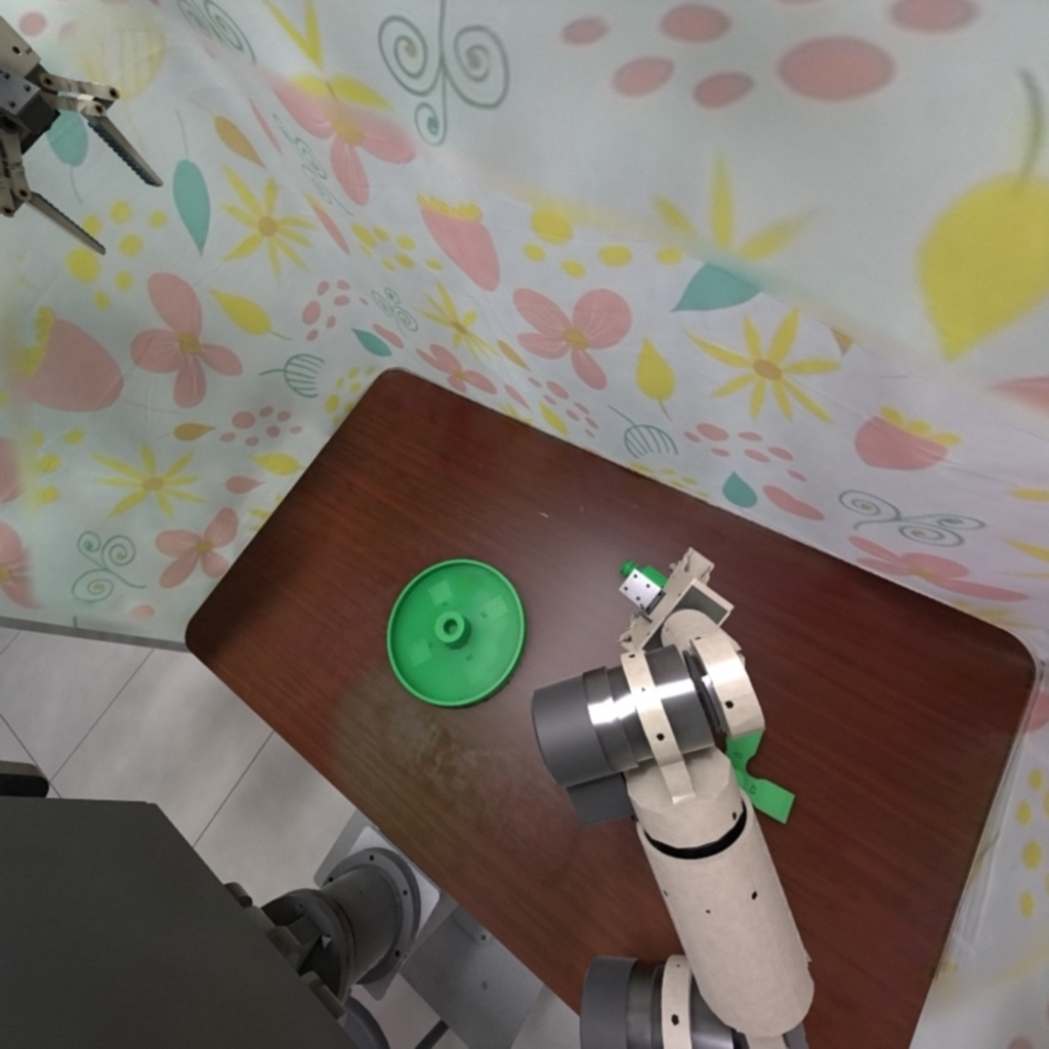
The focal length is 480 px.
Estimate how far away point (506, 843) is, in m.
0.585
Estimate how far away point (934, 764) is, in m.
0.524
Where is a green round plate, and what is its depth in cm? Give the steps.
Pixel: (477, 626)
Edges: (404, 686), (509, 581)
Size in pixels = √((509 - 404)² + (686 - 581)²) = 148 px
Real size ≈ 20.6 cm
Distance = focal length · real size / size in pixels = 480 · 20.6 / 148 = 66.8 cm
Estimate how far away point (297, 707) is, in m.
0.707
